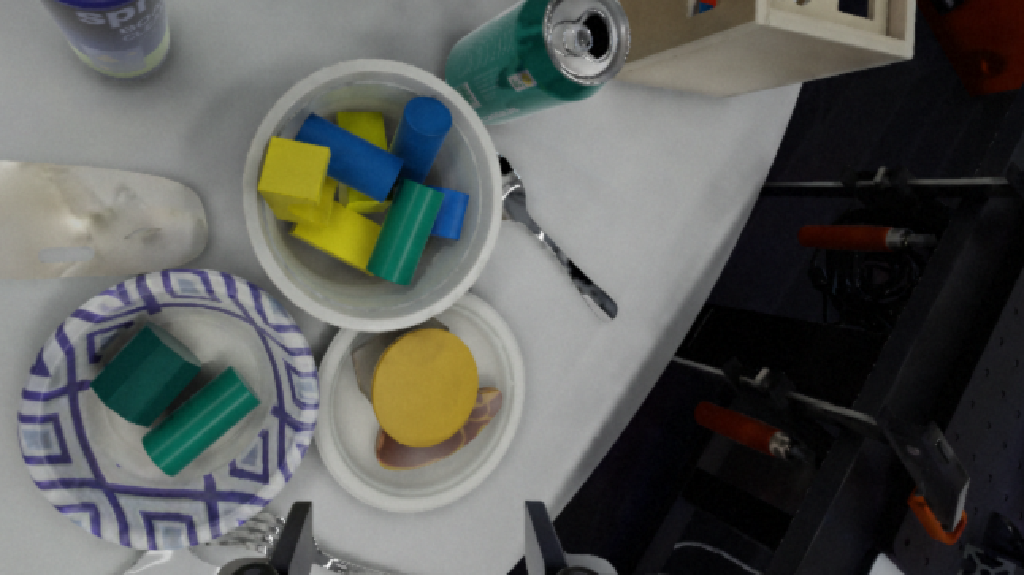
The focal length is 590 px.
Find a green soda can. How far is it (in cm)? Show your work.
Position in the image: (571, 40)
Opposite edges: (510, 8), (571, 102)
Apparent size = √((571 − 510)² + (102 − 8)²) = 112 px
Actual size ≈ 6.3 cm
Depth = focal length × actual size / apparent size = 590 × 6.3 / 112 = 33.2 cm
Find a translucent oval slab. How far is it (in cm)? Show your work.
Position in the image: (11, 222)
Opposite edges: (67, 276), (74, 166)
Apparent size = √((74 − 67)² + (276 − 166)²) = 110 px
Actual size ≈ 6.2 cm
Depth = focal length × actual size / apparent size = 590 × 6.2 / 110 = 33.3 cm
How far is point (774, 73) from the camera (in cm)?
42.9
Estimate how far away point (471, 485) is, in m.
0.409
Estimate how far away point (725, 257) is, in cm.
51.5
